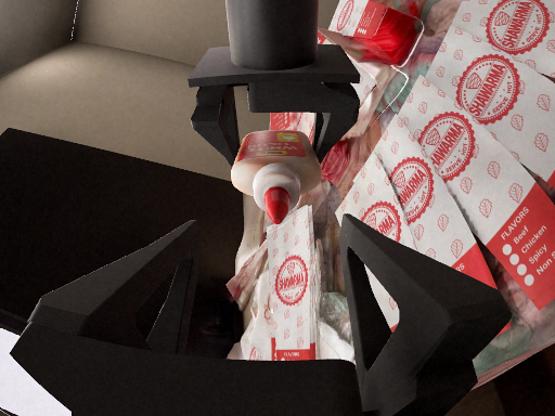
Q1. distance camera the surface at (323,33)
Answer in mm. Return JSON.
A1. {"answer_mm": 426}

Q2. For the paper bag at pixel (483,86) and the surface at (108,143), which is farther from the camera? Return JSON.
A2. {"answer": "surface at (108,143)"}

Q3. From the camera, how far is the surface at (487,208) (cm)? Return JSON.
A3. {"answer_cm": 18.7}

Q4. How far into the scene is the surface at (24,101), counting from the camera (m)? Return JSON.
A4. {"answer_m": 1.032}

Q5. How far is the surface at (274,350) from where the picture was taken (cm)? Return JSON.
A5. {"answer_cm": 39.8}

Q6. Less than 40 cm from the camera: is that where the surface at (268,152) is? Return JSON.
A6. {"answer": true}

